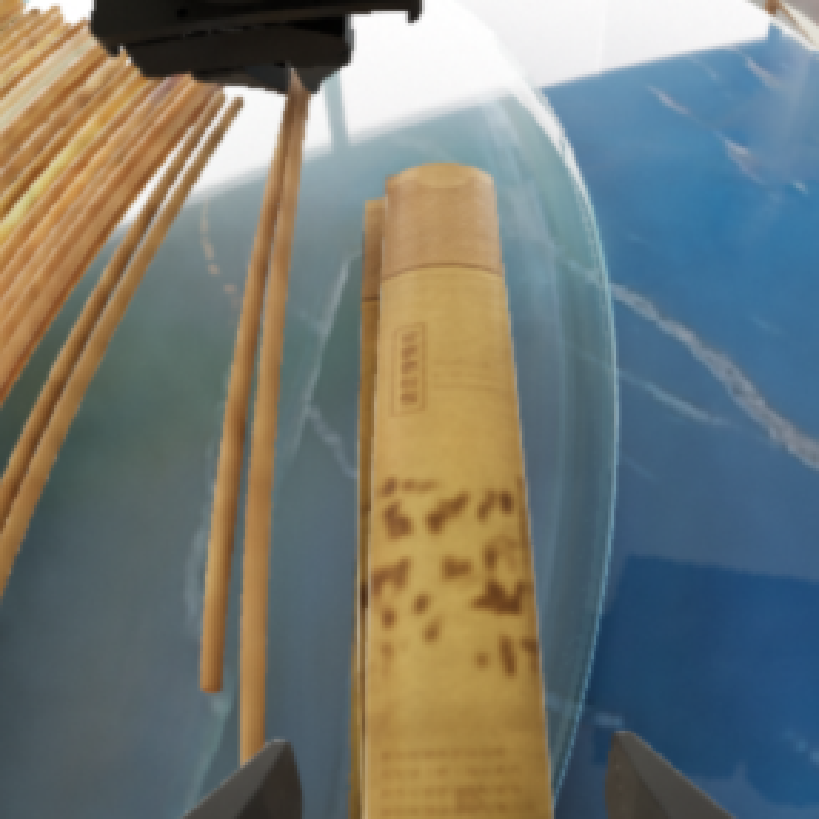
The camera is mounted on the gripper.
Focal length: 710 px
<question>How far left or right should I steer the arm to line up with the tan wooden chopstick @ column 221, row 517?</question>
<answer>Left by 52 mm</answer>
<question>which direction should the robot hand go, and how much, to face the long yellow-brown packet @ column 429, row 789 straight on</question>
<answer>Left by 4 mm; down by 13 mm</answer>
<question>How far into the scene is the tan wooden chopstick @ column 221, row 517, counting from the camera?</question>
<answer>About 154 mm</answer>
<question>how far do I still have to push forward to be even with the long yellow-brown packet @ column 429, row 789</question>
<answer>About 8 mm</answer>
